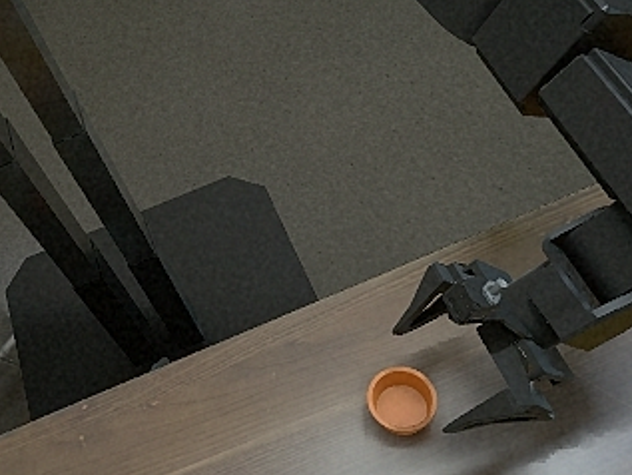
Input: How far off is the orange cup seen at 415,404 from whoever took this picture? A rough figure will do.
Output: 78 cm or so.
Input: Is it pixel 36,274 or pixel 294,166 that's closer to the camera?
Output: Should be pixel 36,274.
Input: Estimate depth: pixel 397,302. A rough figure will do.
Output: 83 cm or so.
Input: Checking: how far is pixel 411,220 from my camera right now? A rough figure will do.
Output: It's roughly 188 cm from the lens.
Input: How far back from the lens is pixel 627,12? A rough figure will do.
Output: 61 cm.
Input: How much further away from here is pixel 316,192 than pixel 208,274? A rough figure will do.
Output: About 37 cm.
